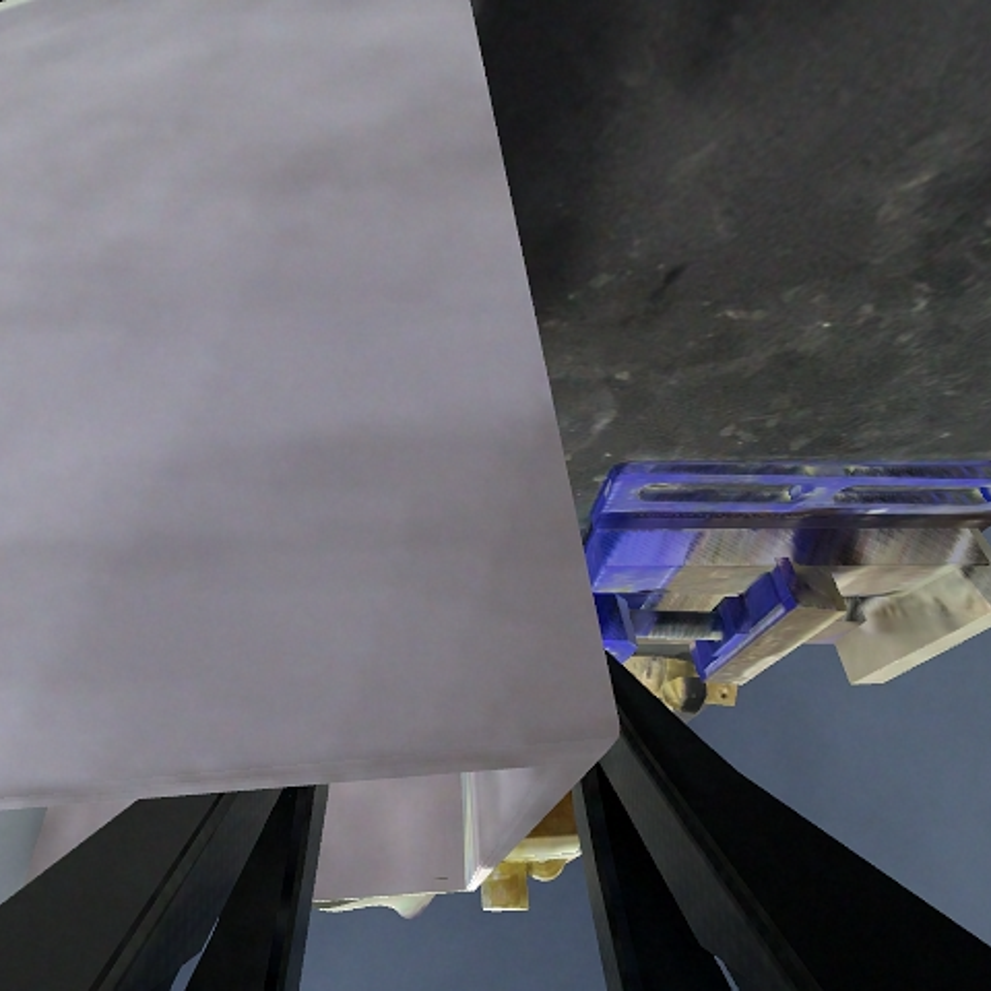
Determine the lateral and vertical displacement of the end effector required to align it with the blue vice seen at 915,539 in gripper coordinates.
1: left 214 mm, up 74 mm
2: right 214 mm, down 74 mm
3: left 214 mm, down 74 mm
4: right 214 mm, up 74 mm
2
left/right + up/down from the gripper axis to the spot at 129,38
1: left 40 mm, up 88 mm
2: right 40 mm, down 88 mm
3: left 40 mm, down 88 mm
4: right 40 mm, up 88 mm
1
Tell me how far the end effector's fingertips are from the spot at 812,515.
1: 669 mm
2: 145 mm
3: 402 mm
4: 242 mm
4
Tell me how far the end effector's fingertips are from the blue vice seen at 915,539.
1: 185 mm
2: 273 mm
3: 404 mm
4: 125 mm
2
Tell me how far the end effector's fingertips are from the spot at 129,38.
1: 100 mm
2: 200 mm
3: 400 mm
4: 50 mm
1
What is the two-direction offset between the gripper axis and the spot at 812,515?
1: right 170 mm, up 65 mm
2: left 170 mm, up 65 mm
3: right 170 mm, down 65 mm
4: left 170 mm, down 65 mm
3
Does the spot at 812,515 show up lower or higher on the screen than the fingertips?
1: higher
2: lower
1
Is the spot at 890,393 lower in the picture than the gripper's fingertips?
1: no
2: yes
1
